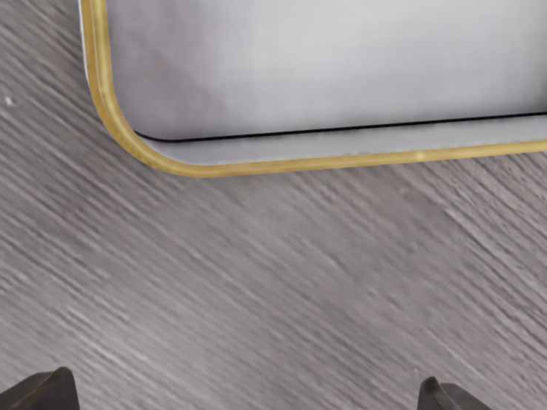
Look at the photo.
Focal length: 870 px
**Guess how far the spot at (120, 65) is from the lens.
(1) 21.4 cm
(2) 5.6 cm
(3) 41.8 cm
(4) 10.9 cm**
1

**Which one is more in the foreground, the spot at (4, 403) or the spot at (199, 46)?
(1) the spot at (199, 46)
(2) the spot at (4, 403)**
2

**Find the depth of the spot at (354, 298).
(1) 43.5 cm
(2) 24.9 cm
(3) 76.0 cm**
2

